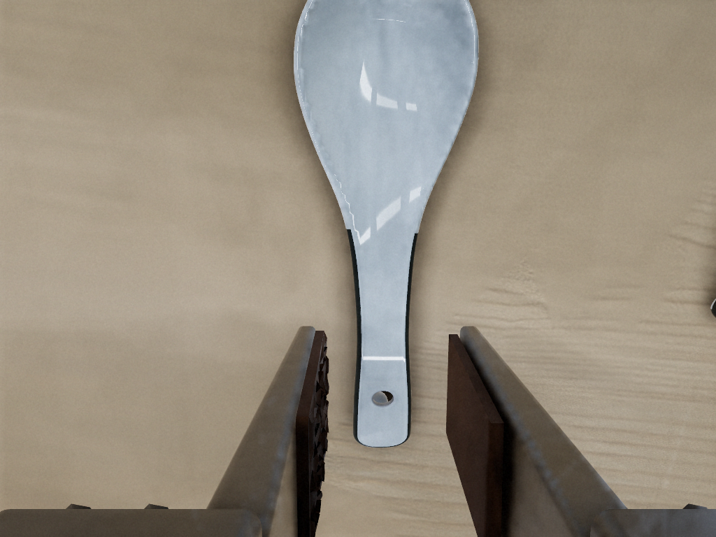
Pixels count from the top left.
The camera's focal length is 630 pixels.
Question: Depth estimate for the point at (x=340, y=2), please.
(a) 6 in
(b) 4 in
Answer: a

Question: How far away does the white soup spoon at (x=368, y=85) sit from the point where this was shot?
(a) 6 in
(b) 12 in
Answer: a

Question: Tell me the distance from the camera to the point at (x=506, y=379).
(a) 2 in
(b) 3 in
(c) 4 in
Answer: c

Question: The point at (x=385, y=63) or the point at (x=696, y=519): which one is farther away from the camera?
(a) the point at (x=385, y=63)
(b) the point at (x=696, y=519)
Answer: a

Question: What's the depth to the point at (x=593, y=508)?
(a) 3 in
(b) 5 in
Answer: a

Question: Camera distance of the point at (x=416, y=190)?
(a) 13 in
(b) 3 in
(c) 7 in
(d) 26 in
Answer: c

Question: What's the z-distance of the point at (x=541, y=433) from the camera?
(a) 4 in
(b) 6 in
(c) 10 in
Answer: a

